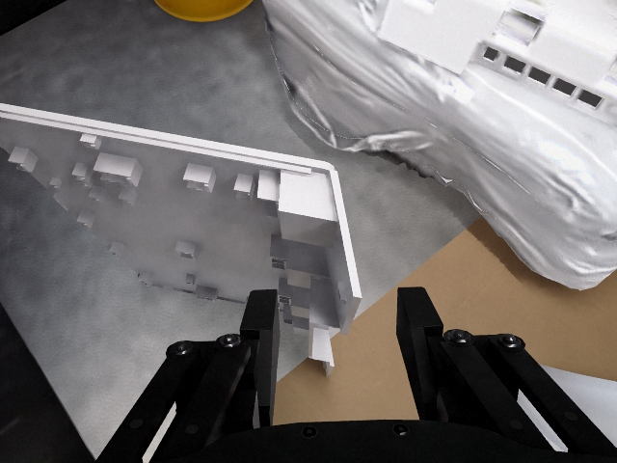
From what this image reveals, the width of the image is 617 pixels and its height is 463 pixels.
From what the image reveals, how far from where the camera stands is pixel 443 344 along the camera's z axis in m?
0.109

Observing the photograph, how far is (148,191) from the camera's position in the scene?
21.0 centimetres

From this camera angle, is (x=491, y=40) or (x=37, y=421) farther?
(x=37, y=421)

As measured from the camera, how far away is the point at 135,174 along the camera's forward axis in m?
0.185

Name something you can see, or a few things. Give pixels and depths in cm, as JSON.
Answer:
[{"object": "white housing", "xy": [189, 212], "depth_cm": 22.3}]

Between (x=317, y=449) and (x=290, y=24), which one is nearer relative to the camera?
(x=317, y=449)

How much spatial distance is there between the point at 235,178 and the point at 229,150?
0.019 m

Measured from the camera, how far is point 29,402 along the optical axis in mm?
778

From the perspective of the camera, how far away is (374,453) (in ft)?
0.259

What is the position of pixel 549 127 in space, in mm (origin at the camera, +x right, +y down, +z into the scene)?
(147, -63, 308)

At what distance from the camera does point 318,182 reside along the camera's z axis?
16.4 cm

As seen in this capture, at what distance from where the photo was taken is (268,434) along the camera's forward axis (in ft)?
0.273

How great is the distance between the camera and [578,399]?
336 mm

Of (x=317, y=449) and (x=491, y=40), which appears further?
(x=491, y=40)

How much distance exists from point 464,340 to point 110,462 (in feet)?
0.236

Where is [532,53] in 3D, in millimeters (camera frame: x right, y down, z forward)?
(130, -103, 294)

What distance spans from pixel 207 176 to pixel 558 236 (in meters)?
0.248
